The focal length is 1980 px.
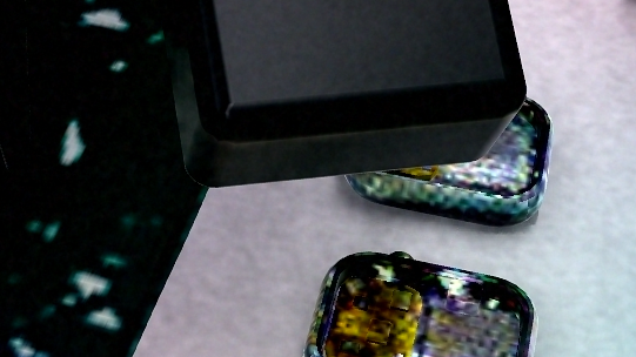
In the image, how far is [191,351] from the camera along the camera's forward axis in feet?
1.344

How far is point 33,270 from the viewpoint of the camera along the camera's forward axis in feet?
1.396

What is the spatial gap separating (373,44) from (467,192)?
19.7cm

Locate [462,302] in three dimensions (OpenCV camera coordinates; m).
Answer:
(0.030, 0.026, 0.415)

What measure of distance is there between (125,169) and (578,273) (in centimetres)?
10.5

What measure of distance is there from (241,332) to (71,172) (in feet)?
0.205

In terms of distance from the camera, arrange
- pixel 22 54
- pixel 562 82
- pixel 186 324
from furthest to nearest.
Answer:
pixel 562 82 > pixel 186 324 > pixel 22 54

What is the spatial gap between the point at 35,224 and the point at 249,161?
0.646 feet

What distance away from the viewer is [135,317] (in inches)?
16.47

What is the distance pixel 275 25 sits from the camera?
24.2 cm

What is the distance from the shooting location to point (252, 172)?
25.1 cm

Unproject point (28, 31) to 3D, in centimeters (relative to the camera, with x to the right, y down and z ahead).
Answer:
(-7.1, -3.6, 48.3)

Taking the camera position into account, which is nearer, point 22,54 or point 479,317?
point 22,54

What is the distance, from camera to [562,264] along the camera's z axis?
0.438 m

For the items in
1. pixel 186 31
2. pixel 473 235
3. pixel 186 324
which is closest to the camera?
pixel 186 31

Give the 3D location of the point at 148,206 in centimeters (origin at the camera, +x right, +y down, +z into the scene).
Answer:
(-3.8, 0.6, 44.3)

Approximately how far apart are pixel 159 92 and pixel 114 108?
0.040ft

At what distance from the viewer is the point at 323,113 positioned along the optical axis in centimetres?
24.0

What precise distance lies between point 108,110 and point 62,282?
0.185 ft

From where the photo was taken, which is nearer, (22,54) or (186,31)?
(186,31)

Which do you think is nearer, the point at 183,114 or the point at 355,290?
the point at 183,114

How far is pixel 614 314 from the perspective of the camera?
1.407ft

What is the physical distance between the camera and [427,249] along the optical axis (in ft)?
1.437
